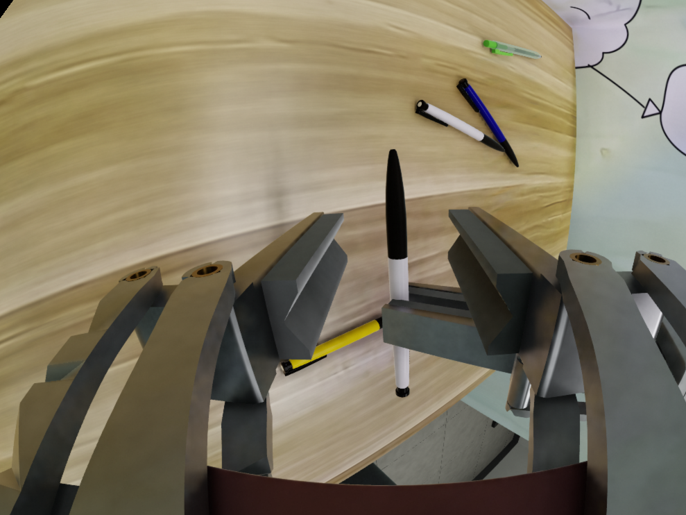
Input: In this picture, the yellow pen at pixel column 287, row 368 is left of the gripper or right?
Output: left
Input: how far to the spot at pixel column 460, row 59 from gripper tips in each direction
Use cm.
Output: right: 6.3, then up: 12.6, then forward: 21.0
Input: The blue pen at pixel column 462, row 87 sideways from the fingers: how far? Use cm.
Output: right: 6.4
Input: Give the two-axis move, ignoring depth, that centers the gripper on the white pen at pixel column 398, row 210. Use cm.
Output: right: 0.1, then up: 0.4
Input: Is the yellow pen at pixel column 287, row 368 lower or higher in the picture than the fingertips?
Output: lower
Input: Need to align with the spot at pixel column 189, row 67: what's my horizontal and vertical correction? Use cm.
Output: left: 11.8, then up: 9.1
